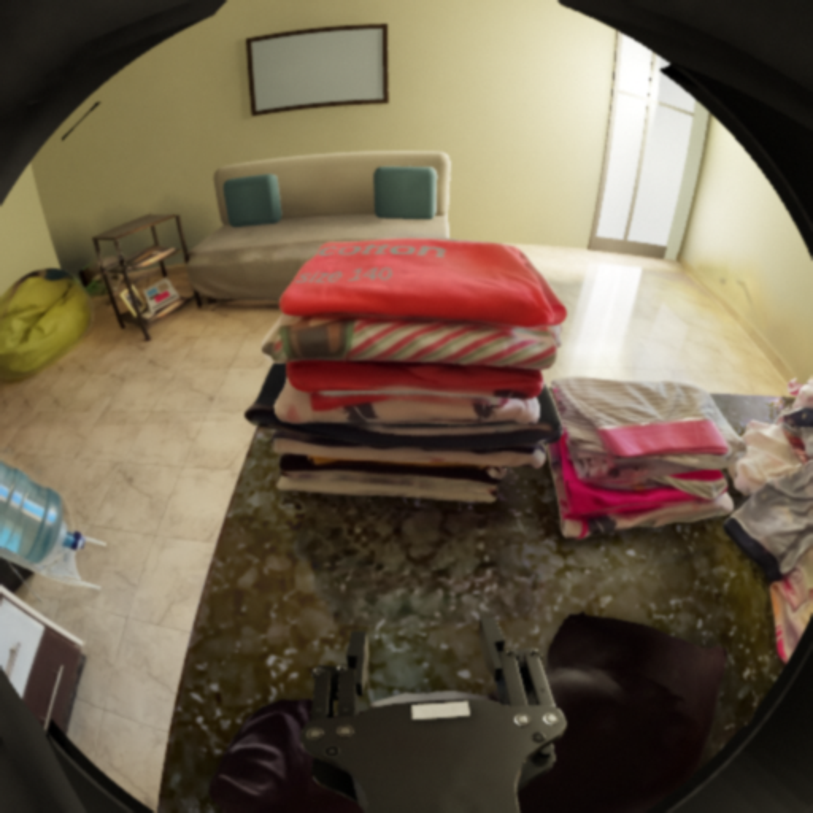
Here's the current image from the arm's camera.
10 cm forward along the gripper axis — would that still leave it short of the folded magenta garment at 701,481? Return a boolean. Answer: True
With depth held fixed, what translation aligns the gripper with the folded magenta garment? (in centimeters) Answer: 31.6 cm right / 0.7 cm up
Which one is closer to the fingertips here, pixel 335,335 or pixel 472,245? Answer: Pixel 335,335
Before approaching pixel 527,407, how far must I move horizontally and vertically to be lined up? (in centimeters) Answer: 9.2 cm right / 9.4 cm up
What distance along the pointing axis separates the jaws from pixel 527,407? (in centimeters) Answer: About 15.2 cm
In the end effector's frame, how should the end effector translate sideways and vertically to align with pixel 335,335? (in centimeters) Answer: 5.6 cm left / 14.8 cm up
